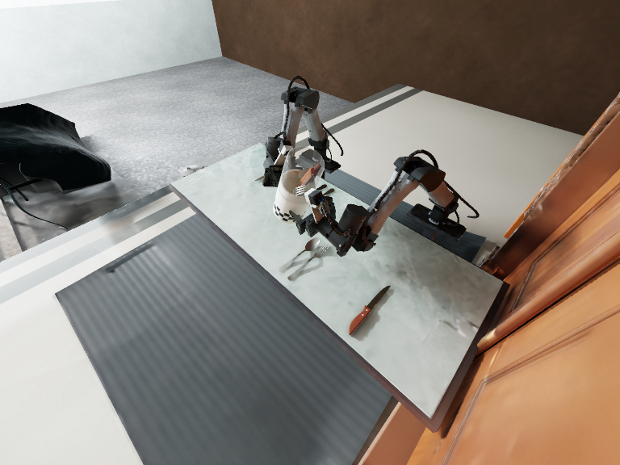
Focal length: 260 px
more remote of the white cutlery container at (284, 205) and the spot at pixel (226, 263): the spot at pixel (226, 263)
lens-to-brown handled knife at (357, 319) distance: 74.3 centimeters
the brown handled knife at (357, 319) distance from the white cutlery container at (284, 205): 39.0 centimeters
